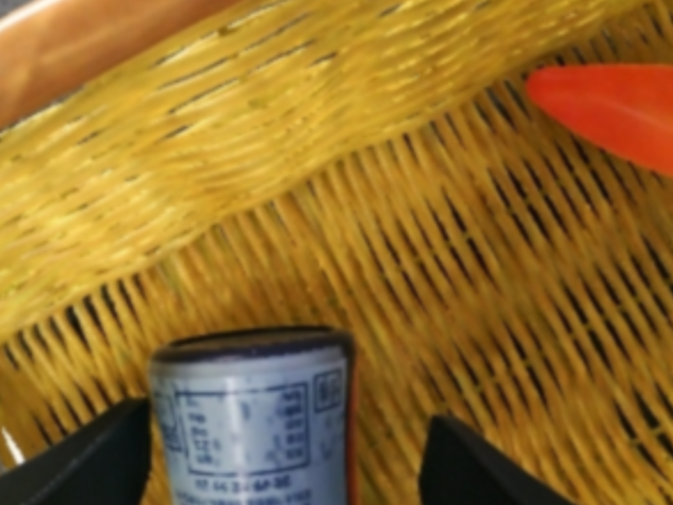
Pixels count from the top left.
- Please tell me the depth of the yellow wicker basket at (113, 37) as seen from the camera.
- Approx. 7.3 centimeters
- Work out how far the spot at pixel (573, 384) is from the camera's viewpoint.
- Approx. 15.1 centimeters
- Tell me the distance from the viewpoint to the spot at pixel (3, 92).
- Approx. 7.0 centimeters
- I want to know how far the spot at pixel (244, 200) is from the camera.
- Approx. 13.1 centimeters
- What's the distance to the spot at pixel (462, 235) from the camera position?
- Approx. 14.8 centimeters
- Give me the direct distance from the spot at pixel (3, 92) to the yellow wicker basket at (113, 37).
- Approx. 1.8 centimeters
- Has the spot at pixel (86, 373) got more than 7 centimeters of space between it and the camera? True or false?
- True
